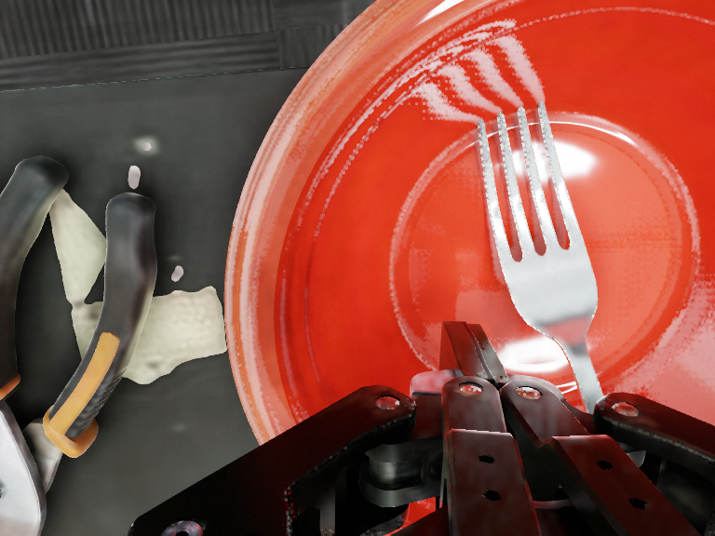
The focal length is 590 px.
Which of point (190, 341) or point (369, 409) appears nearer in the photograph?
point (369, 409)

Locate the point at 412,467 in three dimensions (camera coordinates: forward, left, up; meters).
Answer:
(0.120, -0.011, -0.041)

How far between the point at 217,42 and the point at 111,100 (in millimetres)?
756

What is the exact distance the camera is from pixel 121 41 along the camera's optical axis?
85.9 cm

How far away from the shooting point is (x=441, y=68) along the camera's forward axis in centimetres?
13.1

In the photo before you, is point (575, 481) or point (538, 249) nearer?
point (575, 481)

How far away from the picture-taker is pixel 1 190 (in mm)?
178

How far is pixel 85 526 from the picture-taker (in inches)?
8.55

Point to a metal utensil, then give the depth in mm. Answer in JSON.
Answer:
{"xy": [546, 300], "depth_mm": 172}

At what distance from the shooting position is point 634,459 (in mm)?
116

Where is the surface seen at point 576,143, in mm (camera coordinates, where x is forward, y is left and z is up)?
(173, -64, 36)

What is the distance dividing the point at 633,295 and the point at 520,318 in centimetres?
3.6

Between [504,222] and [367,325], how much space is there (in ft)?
0.17

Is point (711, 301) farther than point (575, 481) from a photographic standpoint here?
Yes

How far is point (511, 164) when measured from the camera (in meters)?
0.17

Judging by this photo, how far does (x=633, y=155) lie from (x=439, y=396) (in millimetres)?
98

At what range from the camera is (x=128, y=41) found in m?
0.86

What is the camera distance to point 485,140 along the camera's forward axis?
0.553 ft
